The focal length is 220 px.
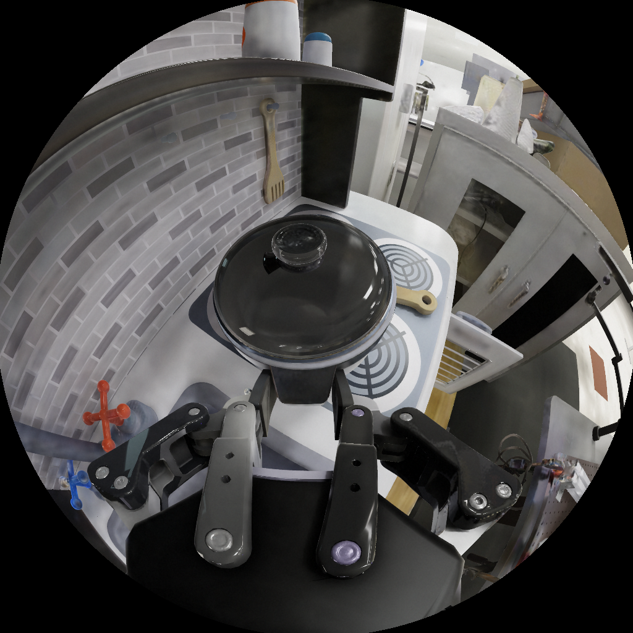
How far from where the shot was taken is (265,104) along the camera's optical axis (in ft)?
0.523

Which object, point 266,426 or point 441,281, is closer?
point 266,426

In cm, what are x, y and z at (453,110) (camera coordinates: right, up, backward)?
(38.6, 58.1, -33.8)

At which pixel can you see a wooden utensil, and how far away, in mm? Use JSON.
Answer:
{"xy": [407, 297], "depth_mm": 228}

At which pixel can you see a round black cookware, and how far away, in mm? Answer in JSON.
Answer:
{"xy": [331, 274], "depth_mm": 122}

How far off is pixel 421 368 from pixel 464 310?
0.776 m

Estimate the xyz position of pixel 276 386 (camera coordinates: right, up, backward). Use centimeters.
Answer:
(-2.1, -3.6, -10.9)

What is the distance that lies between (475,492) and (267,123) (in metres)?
0.323

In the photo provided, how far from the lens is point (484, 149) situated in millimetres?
330

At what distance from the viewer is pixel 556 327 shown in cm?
52.3

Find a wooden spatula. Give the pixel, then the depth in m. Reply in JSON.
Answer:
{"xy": [274, 191], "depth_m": 0.269}

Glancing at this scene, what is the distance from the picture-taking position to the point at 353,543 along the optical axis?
27mm

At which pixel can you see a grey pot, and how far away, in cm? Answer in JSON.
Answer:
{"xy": [303, 387], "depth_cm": 10.9}

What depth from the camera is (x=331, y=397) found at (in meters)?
0.183

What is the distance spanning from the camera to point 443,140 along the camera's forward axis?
37.6 centimetres

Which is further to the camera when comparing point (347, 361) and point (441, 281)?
point (441, 281)

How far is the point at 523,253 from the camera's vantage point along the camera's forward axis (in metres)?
0.462

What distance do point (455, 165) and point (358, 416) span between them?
663mm

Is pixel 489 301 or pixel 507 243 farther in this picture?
pixel 489 301

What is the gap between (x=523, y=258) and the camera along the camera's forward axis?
18.62 inches

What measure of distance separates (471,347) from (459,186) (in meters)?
0.441
